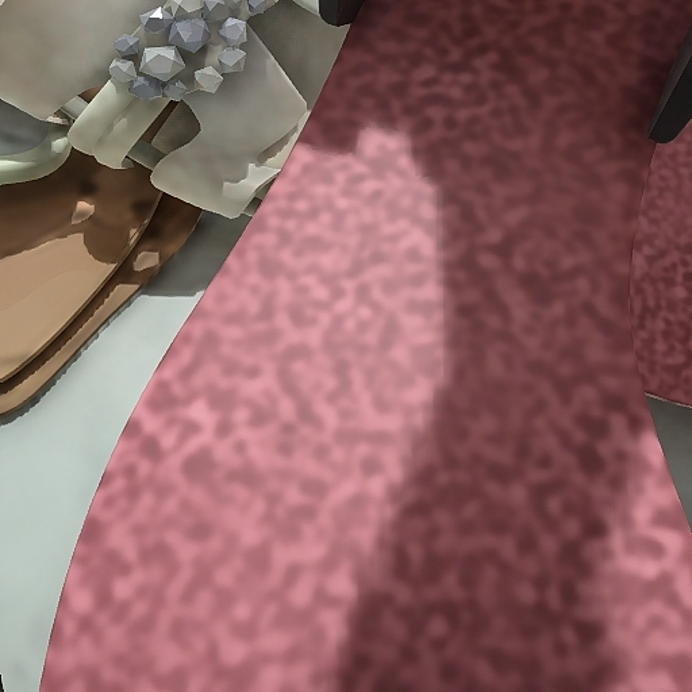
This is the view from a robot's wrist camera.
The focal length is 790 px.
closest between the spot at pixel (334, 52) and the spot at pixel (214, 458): the spot at pixel (214, 458)
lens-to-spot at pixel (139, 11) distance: 20.1 centimetres
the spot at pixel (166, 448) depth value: 10.7 centimetres
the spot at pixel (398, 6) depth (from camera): 13.5 centimetres
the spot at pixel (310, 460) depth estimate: 10.6 centimetres
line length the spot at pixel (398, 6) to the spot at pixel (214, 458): 8.3 centimetres
